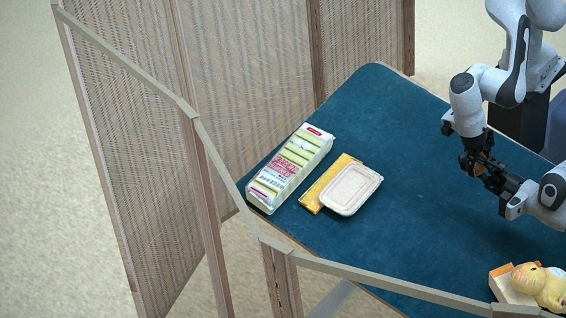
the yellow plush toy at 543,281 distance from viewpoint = 4.1 metres
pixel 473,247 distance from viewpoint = 4.3 metres
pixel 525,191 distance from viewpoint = 4.1 metres
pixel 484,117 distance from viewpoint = 4.1 metres
